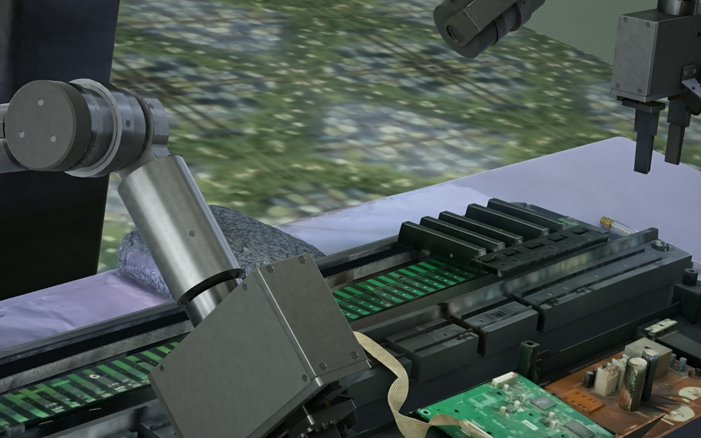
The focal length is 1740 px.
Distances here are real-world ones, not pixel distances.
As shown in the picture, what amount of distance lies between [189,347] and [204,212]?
8.7cm

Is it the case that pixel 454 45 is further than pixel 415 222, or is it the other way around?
pixel 454 45

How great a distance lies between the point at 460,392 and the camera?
4.623 ft

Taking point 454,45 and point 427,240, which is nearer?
point 427,240

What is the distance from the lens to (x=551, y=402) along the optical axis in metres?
1.431

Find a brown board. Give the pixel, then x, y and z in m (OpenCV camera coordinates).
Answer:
(638, 432), at (0.220, 0.163, 1.325)

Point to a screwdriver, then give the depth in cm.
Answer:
(619, 226), 190.8 cm

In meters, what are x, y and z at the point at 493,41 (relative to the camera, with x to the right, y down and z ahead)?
(0.164, -0.204, 1.995)

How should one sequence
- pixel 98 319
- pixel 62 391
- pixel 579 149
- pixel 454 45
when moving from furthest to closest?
pixel 579 149, pixel 454 45, pixel 98 319, pixel 62 391

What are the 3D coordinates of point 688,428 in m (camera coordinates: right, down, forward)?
(0.256, 0.159, 1.317)

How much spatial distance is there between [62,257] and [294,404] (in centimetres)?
75.4

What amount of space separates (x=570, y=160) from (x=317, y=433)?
1103mm

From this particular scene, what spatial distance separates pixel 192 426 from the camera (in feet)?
3.687

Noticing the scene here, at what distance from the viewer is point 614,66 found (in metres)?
1.779

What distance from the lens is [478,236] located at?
1.613 m

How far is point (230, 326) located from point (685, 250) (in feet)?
3.082

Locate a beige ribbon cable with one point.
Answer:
(408, 424)

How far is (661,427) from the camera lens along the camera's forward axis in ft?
4.750

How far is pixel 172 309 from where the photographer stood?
1.434 metres

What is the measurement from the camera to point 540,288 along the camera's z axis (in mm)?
1566
